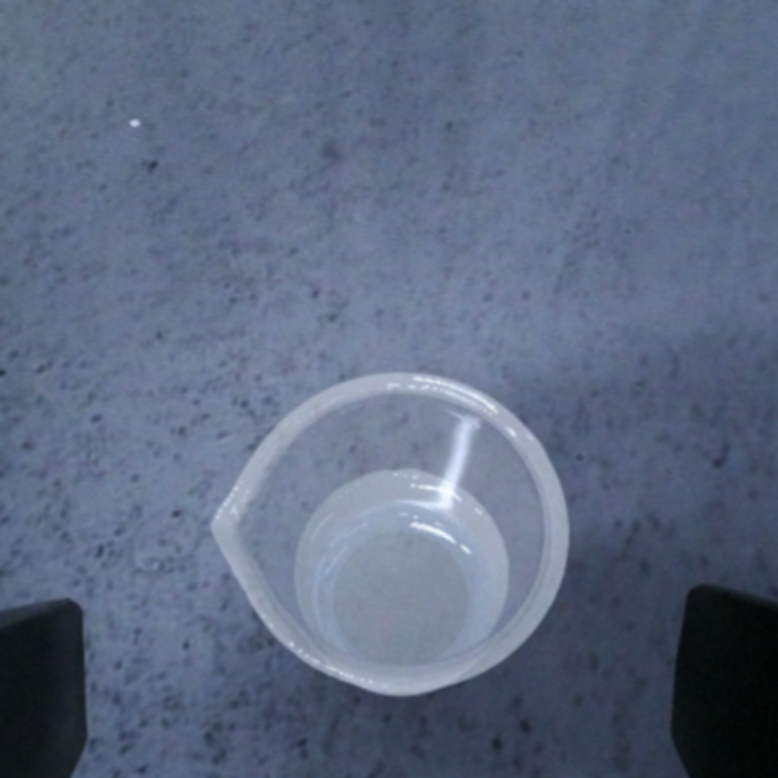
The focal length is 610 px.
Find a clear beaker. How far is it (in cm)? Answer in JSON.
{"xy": [353, 563], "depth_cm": 12.3}
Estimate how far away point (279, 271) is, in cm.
18.7
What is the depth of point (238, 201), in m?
0.199
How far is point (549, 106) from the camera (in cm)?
21.6
